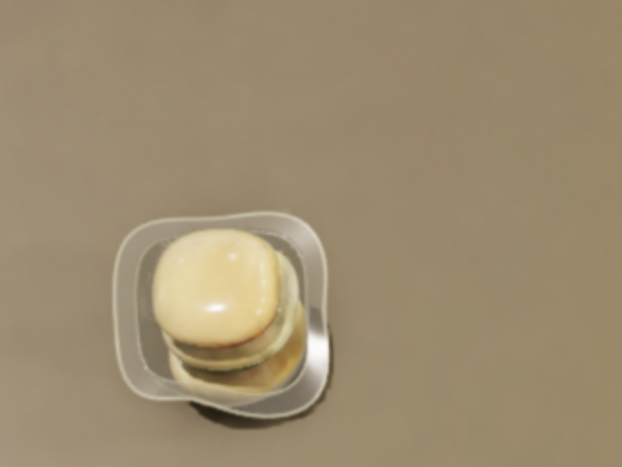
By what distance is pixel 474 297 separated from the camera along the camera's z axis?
3.007 feet

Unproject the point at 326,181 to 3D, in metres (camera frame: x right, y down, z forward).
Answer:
(0.003, -0.010, 0.924)

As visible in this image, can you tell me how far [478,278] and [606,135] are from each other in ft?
0.12

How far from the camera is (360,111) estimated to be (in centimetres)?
92.8

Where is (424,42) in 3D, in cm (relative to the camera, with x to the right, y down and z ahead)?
(2.1, -3.6, 93.3)

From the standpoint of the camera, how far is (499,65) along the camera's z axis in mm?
931

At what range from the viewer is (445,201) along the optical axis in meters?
0.92

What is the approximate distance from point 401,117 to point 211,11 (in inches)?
1.61

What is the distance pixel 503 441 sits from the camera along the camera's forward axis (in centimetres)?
90.8

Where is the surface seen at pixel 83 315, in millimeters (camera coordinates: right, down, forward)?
(-42, 15, 915)

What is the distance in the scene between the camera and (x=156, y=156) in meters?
0.93

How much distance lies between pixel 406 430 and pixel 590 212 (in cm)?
5.4

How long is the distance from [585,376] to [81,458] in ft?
0.30

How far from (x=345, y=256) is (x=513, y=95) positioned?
0.04m

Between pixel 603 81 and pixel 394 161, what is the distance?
42 millimetres

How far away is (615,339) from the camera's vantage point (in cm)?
91.4

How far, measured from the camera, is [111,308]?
0.92 meters

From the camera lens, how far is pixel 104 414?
90.9 centimetres
